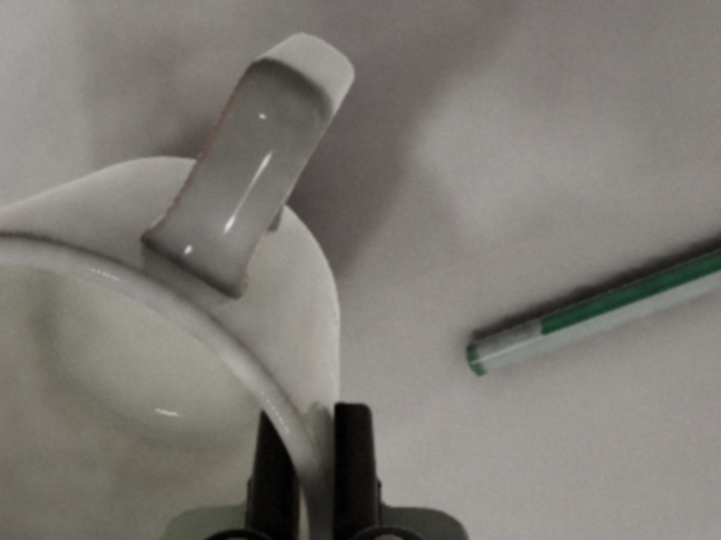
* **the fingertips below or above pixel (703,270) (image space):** below
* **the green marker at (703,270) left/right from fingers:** right by 4 inches
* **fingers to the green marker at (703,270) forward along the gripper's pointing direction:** 3 inches
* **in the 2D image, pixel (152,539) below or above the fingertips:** below
